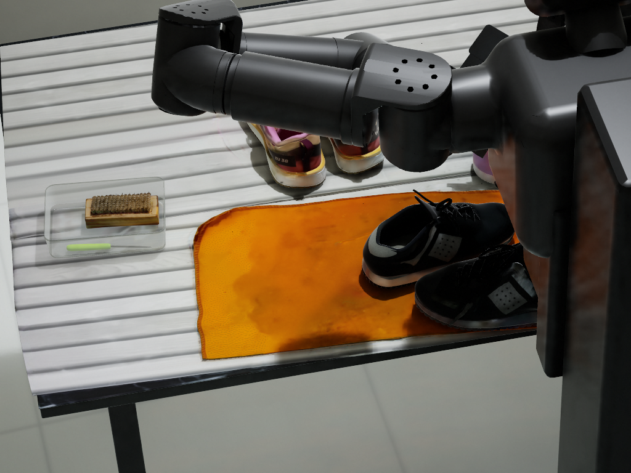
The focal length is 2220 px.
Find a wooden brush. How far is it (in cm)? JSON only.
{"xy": [106, 206], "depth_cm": 325.5}
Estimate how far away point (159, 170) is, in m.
3.358
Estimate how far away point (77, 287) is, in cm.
318.8
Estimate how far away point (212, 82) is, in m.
2.653
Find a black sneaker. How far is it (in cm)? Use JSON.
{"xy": [498, 302], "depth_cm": 305.9}
